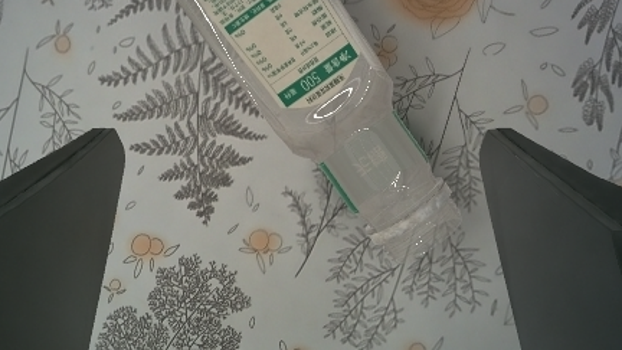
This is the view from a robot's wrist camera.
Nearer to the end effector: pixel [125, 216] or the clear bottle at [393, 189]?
the clear bottle

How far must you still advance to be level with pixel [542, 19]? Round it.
5 inches

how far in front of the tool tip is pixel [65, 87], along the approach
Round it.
5 inches

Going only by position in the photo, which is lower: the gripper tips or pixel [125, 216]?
pixel [125, 216]

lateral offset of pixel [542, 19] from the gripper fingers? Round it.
right 5 inches

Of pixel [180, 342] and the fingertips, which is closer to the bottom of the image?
pixel [180, 342]

